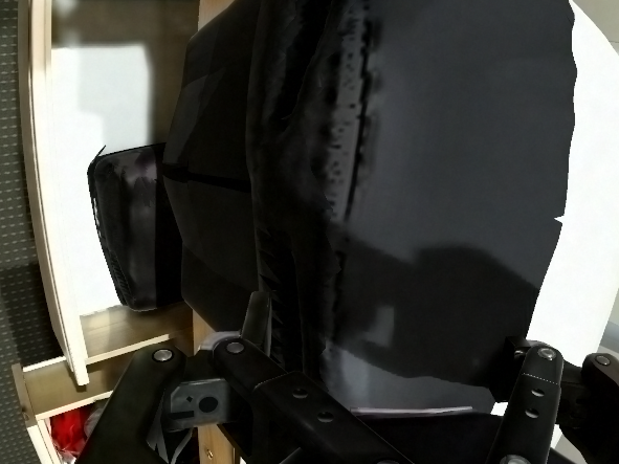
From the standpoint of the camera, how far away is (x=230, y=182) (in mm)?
262

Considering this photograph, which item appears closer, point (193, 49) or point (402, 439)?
point (402, 439)

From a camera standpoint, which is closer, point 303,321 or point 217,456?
point 303,321

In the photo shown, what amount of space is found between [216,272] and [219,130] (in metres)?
0.101

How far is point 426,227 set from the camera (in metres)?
0.121

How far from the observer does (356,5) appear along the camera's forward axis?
0.122m

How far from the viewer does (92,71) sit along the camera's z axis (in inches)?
25.55

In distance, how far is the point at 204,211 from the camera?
0.923 feet

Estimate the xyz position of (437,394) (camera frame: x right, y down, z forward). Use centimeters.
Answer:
(4.3, 5.3, 13.9)

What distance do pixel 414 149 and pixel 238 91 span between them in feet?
0.462

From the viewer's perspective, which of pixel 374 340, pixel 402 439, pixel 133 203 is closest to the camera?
pixel 402 439

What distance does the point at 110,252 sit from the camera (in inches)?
28.25

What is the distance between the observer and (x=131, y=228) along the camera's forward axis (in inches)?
27.28

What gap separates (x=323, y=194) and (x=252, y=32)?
13.0cm

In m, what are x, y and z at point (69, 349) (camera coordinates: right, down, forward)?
(-0.346, 0.166, 0.566)

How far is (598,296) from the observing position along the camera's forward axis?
930 millimetres

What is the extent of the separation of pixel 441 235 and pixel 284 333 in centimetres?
7.6

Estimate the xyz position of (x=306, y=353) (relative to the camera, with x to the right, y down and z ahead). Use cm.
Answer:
(-0.1, 4.3, 15.4)

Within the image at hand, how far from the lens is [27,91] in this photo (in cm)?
49.4

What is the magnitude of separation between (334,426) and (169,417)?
50 millimetres

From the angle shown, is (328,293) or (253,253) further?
(253,253)

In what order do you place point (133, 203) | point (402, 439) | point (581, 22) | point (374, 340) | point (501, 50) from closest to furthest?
point (402, 439) < point (501, 50) < point (374, 340) < point (581, 22) < point (133, 203)

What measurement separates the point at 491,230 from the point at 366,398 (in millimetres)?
69
